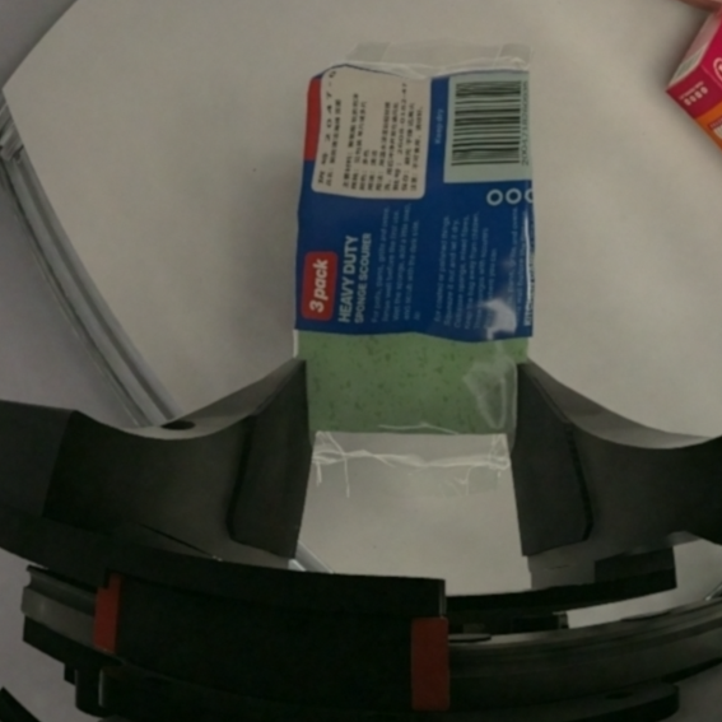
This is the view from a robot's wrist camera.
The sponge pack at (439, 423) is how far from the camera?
5.0 in.
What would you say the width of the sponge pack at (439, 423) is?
2.9 in.
